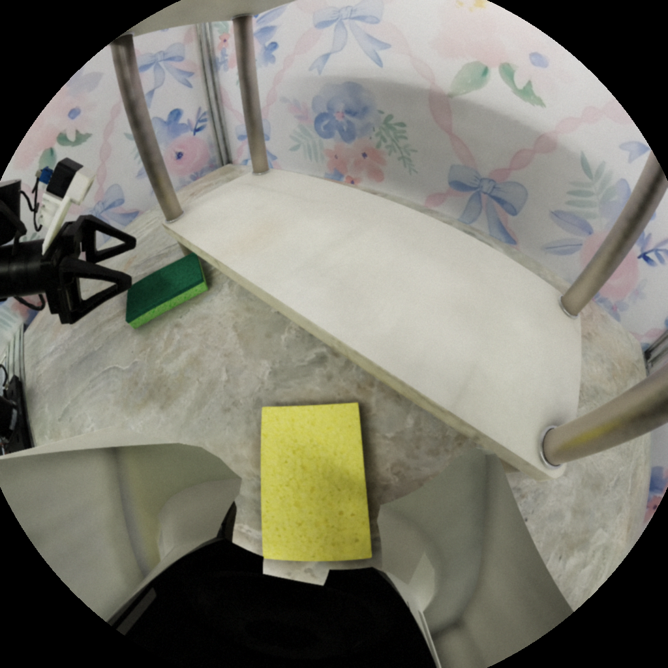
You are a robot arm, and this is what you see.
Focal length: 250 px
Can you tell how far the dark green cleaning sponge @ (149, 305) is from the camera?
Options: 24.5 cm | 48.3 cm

24.5 cm

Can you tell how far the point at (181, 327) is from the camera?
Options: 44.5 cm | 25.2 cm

25.2 cm

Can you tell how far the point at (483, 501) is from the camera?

1.3 cm

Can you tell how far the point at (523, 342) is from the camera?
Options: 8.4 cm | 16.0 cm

16.0 cm

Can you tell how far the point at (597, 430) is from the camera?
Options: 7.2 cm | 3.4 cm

7.2 cm

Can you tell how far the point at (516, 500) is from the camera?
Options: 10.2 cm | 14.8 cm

14.8 cm

